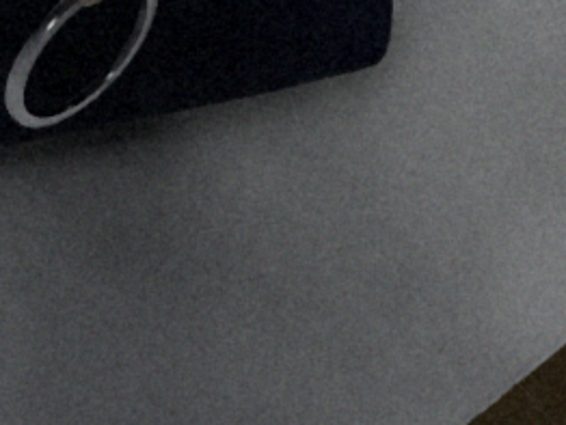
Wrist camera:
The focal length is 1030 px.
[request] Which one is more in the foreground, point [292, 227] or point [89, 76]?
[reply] Going with point [89, 76].
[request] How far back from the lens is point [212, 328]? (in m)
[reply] 0.207 m or so.
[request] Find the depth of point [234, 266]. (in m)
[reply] I'd estimate 0.213 m.
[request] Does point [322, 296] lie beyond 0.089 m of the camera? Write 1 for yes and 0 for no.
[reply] 1
